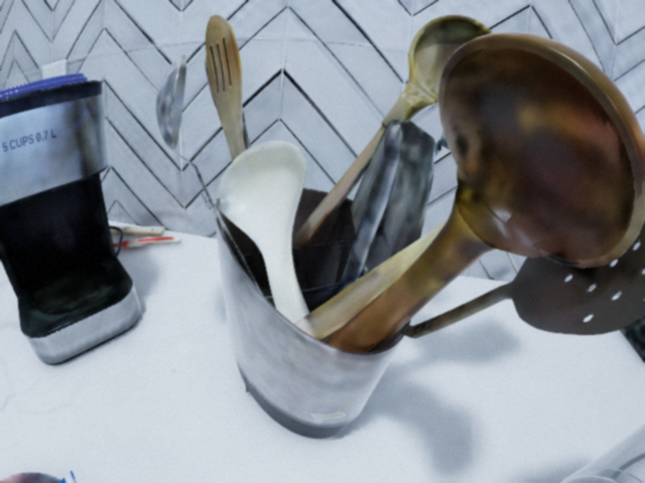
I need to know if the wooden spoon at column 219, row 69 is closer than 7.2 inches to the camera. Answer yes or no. no
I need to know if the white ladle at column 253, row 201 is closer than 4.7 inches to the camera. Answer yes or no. no
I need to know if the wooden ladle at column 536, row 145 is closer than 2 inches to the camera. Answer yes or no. no
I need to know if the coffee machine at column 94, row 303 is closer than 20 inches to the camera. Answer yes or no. yes
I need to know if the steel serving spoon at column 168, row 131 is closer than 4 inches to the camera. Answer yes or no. no
